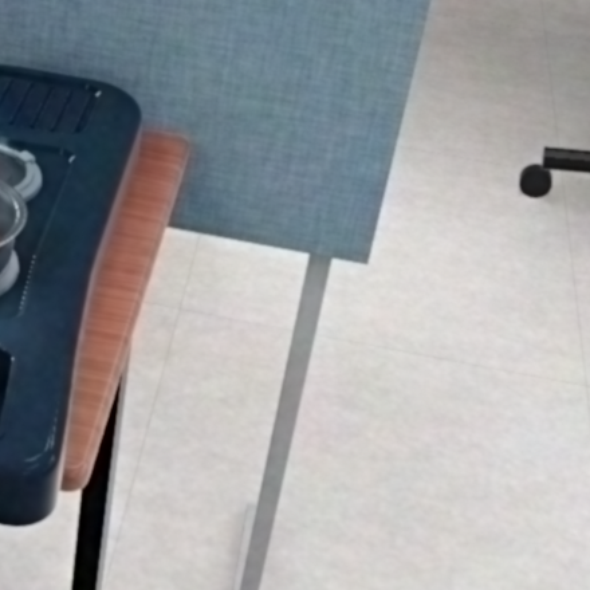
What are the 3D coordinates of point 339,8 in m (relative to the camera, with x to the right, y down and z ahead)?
(0.034, -0.218, 1.080)

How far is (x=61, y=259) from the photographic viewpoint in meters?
0.90

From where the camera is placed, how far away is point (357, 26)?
1.09 metres

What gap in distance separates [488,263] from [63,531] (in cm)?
92.2

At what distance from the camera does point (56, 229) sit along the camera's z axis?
929mm

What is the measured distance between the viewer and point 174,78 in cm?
112.6

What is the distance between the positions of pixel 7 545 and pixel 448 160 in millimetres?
1220

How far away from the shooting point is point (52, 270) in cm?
89.2

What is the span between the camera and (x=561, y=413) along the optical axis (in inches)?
80.04

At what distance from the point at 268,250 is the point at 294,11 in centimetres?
116.8

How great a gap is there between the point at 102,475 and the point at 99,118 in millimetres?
359

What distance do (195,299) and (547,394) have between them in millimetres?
528

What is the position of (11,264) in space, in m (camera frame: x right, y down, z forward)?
(-0.181, -0.019, 0.888)

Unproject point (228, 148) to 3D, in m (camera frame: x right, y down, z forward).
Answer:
(-0.055, -0.121, 1.159)

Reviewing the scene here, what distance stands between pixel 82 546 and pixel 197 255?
0.94 metres

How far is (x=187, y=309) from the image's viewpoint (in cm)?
208.4

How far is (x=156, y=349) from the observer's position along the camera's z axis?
1996mm

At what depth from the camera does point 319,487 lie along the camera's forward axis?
71.97 inches
